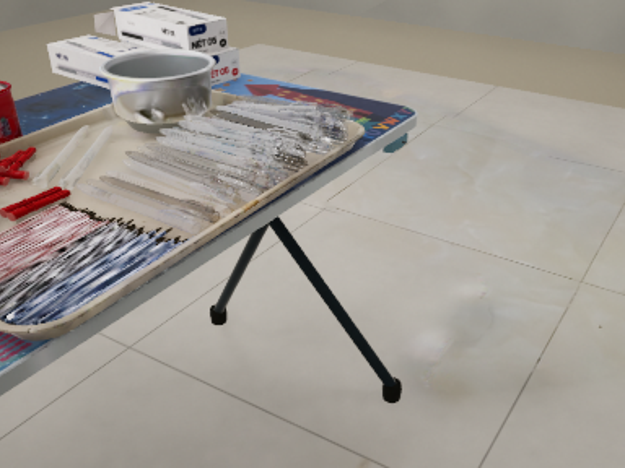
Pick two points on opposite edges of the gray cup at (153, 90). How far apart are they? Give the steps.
Physical size: about 9.9 cm
Opposite edges: (110, 95), (211, 85)
Apparent size = sqrt((211 - 110)^2 + (95 - 85)^2) = 101 px
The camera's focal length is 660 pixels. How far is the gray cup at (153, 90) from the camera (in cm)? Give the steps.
Depth = focal length * physical size / apparent size = 660 * 9.9 / 101 = 64.7 cm
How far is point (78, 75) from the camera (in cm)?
84.3
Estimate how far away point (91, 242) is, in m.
0.48
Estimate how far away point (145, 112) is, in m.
0.65
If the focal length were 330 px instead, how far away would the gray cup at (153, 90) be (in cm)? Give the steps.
Depth = focal length * physical size / apparent size = 330 * 9.9 / 101 = 32.3 cm
